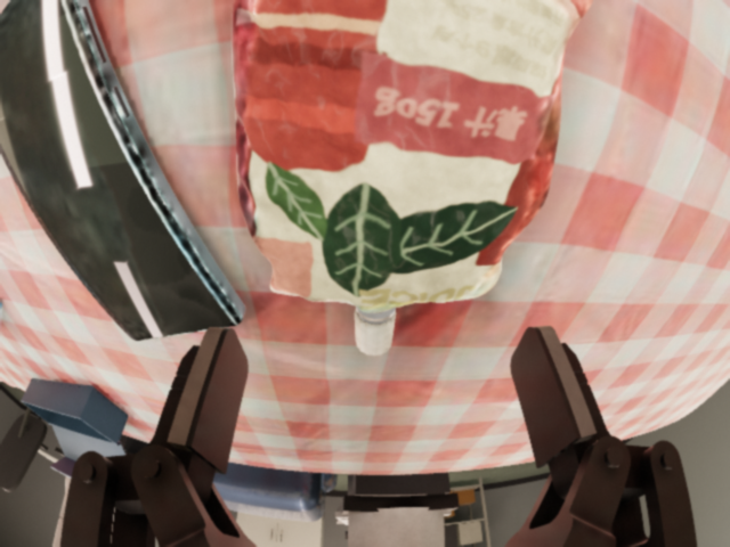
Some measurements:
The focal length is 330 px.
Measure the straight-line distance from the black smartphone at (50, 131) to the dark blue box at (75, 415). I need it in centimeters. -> 23.8 cm.
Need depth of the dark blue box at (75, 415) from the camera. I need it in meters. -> 0.174 m.
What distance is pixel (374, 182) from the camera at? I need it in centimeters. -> 7.3 cm.
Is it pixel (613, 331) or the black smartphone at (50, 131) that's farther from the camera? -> Pixel (613, 331).
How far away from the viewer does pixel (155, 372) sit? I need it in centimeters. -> 17.2 cm.
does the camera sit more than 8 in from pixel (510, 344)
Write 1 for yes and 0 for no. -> 0
